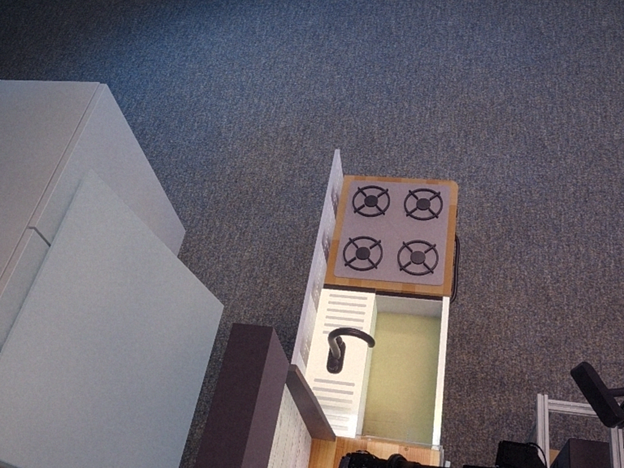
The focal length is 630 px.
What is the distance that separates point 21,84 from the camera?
1.65m

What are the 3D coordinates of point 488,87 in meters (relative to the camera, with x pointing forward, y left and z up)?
(2.401, -0.672, 0.557)

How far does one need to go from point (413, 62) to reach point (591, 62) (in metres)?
0.67

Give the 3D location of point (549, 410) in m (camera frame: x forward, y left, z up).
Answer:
(1.234, -0.464, -0.345)

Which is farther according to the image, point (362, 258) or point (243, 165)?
point (243, 165)

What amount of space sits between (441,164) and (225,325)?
0.93m

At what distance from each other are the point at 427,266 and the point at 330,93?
1.29 m

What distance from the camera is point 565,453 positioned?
49.75 inches

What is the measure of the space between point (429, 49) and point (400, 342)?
60.96 inches

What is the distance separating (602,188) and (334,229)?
108.4 cm

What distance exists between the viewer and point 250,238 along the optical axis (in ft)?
7.09

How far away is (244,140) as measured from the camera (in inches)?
95.40

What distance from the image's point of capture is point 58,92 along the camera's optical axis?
1.61 metres

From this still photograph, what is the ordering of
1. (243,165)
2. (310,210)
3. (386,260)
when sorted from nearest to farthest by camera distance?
1. (386,260)
2. (310,210)
3. (243,165)

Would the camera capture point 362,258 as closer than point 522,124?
Yes

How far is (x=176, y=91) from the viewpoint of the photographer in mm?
2634

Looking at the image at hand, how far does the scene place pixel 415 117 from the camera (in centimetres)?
236.7

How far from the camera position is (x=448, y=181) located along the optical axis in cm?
152.6

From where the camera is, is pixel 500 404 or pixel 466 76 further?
pixel 466 76

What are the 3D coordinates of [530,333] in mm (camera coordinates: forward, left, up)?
(1832, -633, -289)

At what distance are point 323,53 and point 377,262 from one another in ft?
4.85

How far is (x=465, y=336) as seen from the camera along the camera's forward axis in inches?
73.01

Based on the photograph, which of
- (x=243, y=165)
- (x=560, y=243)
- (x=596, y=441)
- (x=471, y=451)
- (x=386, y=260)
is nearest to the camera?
(x=596, y=441)
